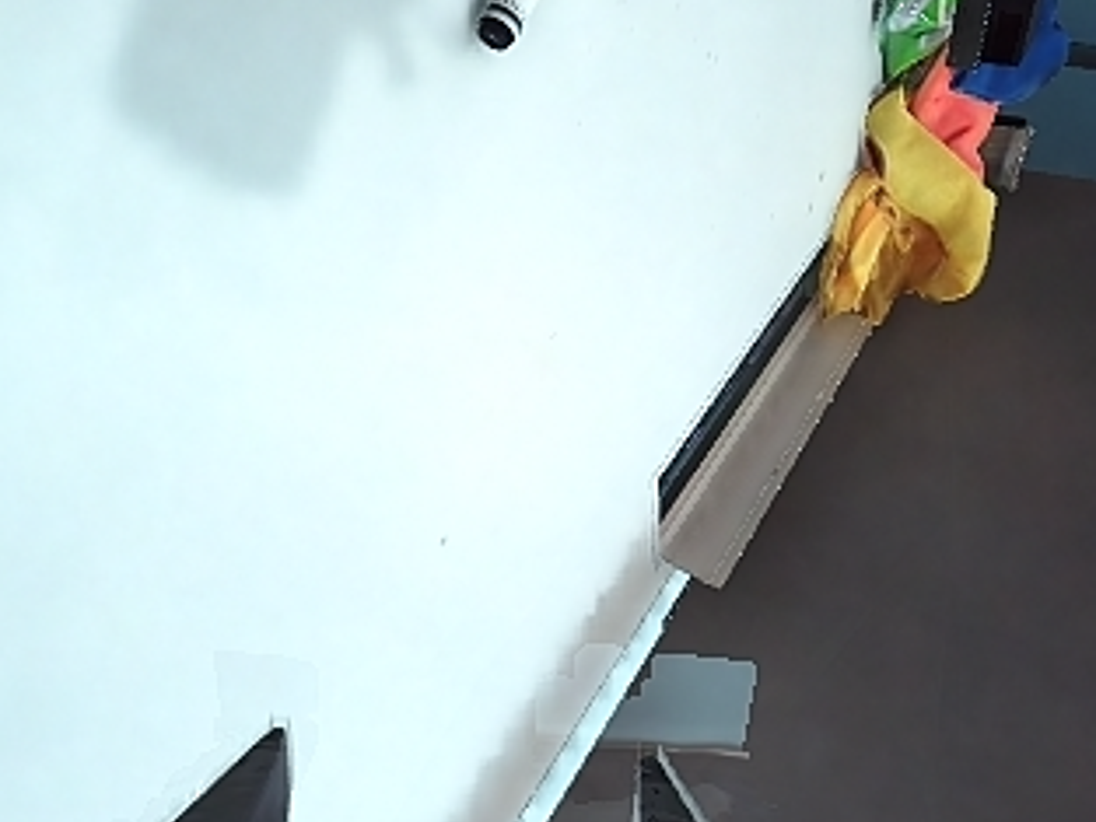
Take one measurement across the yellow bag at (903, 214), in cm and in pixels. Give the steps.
True size ~ 14.2 cm
Endpoints: (844, 195), (990, 242)
Size in pixels = sqrt((990 - 844)**2 + (242 - 195)**2) = 153 px
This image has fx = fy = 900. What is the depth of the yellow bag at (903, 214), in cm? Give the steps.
Depth = focal length * true size / size in pixels = 900 * 14.2 / 153 = 83.5 cm
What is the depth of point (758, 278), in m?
0.699
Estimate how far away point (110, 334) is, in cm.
23.8
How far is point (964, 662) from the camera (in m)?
0.650
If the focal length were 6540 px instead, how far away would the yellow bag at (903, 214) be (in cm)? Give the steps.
Depth = focal length * true size / size in pixels = 6540 * 14.2 / 153 = 607.0 cm
